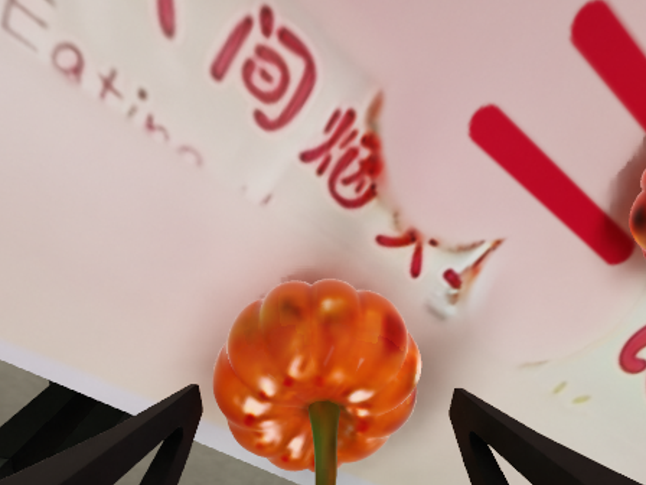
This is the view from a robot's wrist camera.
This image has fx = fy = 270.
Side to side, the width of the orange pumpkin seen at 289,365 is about 74 mm.
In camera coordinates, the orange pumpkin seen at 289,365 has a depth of 88 mm.
